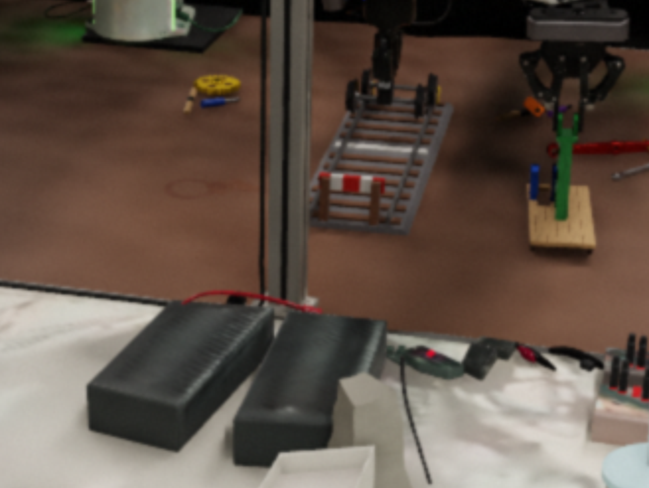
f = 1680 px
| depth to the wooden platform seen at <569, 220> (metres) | 2.24 |
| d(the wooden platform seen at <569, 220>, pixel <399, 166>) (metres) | 0.31 |
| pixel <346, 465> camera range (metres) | 1.60 |
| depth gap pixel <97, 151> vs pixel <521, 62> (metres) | 0.34 |
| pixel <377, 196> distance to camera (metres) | 2.23 |
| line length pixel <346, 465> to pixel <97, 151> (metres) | 1.04 |
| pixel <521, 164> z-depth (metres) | 2.49 |
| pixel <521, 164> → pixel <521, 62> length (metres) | 0.34 |
